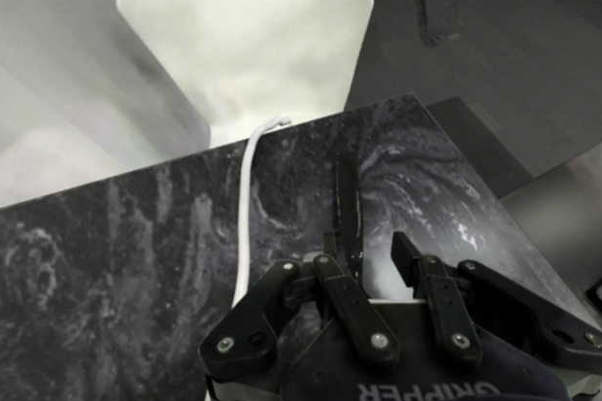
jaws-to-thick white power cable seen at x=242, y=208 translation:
3.8 inches left; 0.6 inches up; 1.4 inches forward.
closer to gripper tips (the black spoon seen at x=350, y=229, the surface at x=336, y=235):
The black spoon seen at x=350, y=229.
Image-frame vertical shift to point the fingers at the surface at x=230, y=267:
Down.
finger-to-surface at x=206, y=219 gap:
5.8 inches.
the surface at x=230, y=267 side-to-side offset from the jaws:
4.3 inches left.
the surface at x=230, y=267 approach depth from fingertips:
0.9 inches.
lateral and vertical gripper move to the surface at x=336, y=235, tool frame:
0.6 inches left; 0.6 inches down.
